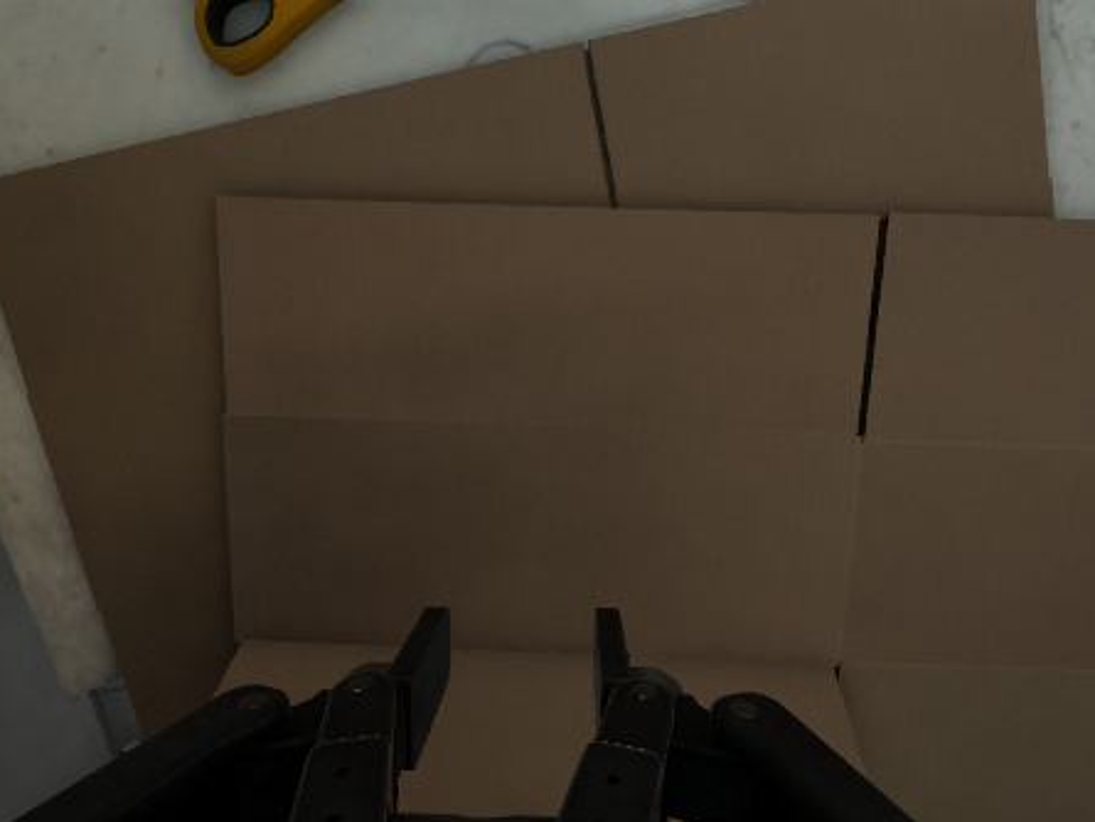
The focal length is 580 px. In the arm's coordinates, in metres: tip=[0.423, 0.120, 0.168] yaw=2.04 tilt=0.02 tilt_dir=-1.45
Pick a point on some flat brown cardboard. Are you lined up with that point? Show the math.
Flat brown cardboard: pixel (749, 89)
Spot straight below the gripper: (552, 502)
Offset right in the picture ~ 0.096 m
Offset up in the picture ~ 0.211 m
Picture right, in the arm's axes = (cos(yaw), sin(yaw)) = (cos(2.04), sin(2.04)) = (-0.452, 0.892)
Picture up, in the arm's axes = (-sin(yaw), cos(yaw)) = (-0.892, -0.452)
Move = offset right * picture right + offset up * picture up = 0.096 * (-0.452, 0.892) + 0.211 * (-0.892, -0.452) = (-0.232, -0.010) m
New position = tip + move = (0.423, 0.120) + (-0.232, -0.010) = (0.191, 0.110) m
Length of the move = sqrt((-0.232)**2 + (-0.010)**2) = 0.232 m
Lined up (within 0.02 m)? 0.232 >= 0.02, so no
